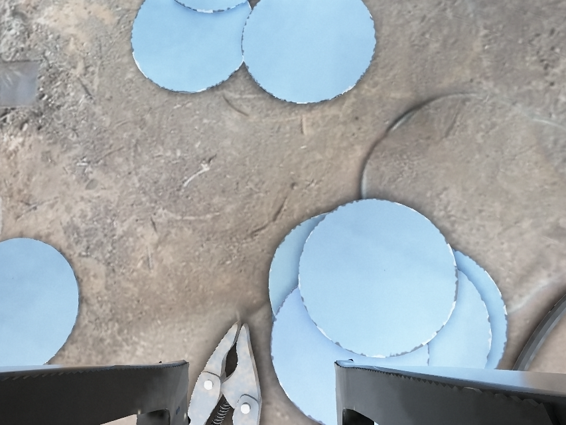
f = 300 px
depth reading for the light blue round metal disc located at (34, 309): 26.5 cm.
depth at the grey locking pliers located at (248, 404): 22.1 cm.
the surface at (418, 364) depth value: 21.3 cm.
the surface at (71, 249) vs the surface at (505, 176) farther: The surface at (71, 249).
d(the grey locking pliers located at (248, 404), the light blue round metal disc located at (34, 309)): 20.5 cm.
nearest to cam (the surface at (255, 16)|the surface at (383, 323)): The surface at (383, 323).
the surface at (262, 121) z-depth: 25.9 cm.
